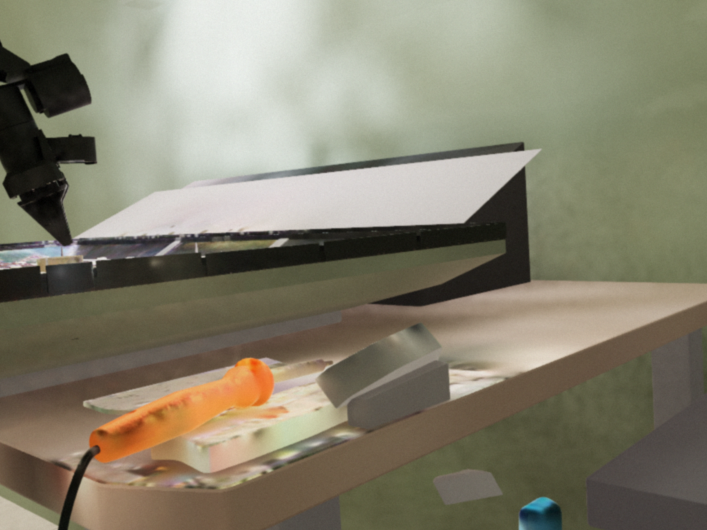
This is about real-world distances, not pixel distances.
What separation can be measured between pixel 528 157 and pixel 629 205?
16.6cm

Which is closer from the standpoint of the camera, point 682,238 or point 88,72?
point 682,238

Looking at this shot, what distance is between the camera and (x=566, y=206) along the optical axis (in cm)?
111.0

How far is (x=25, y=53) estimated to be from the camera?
2275 mm

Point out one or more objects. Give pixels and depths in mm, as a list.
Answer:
- orange handled soldering iron [137,430]: 350 mm

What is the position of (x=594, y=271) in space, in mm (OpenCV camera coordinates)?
(361, 9, 1089)

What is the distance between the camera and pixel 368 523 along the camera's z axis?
4.790ft

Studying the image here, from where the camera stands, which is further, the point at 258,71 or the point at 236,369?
the point at 258,71

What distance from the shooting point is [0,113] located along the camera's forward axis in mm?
885

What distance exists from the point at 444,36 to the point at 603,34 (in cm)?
28.2

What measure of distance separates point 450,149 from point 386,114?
0.513ft

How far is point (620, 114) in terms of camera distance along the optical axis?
1.040 m

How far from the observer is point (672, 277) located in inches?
39.89

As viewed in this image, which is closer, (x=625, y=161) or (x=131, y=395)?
(x=131, y=395)

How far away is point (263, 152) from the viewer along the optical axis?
5.148 feet

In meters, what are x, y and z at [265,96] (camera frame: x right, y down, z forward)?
(-0.186, -0.356, 1.549)

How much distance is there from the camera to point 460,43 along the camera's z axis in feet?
3.970

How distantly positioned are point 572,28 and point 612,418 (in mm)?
585
